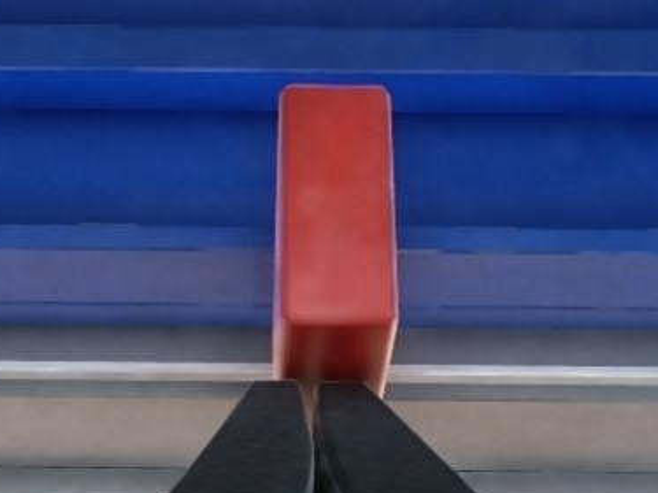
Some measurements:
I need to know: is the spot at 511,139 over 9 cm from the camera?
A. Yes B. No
A.
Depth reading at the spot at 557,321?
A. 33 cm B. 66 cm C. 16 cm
C.
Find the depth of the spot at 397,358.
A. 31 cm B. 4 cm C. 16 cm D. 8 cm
C.
